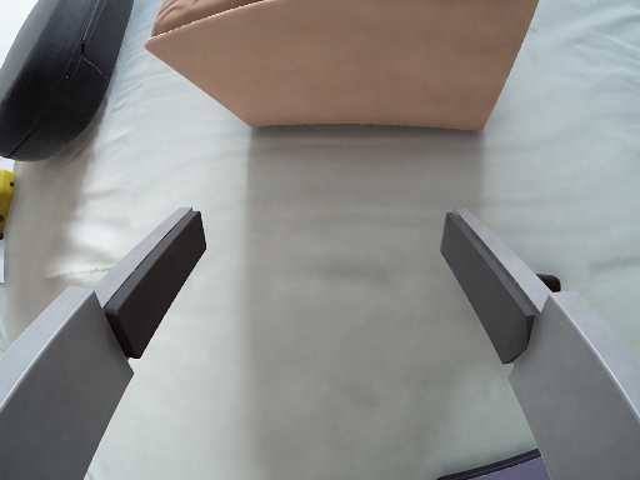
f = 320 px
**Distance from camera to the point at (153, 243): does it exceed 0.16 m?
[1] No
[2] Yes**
[1] No

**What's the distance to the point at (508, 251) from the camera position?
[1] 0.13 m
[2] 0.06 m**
[2] 0.06 m

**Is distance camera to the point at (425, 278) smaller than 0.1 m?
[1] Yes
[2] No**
[2] No

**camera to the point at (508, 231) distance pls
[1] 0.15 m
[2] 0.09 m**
[1] 0.15 m

